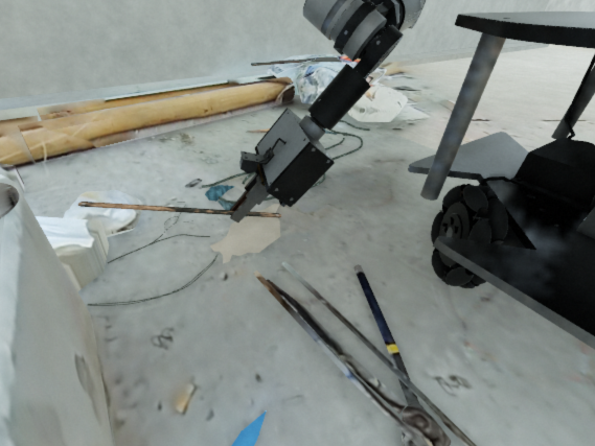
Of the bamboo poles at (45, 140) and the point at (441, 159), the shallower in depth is the point at (441, 159).
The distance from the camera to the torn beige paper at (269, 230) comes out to 51.7 centimetres.
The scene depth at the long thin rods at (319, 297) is 38.9 centimetres.
